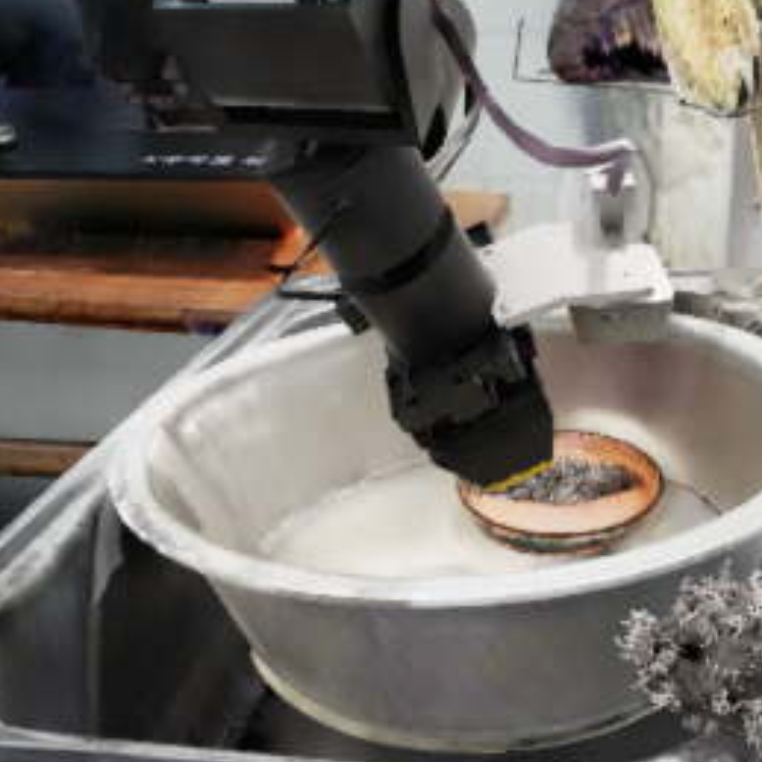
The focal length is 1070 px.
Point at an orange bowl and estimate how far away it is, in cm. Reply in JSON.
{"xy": [563, 533], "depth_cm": 59.6}
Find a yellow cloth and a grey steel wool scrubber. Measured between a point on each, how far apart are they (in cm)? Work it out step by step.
Yellow cloth: pixel (686, 16), depth ≈ 55.6 cm
Grey steel wool scrubber: pixel (575, 486), depth ≈ 64.6 cm
Gap in the image plane ≈ 24.8 cm
Depth gap = 64.6 - 55.6 = 9.0 cm
Distance = sqrt(gap in the image plane^2 + depth gap^2) = sqrt(24.8^2 + 9.0^2) = 26.4 cm
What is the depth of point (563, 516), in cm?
63.5
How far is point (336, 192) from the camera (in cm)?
39.9
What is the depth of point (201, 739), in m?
0.616
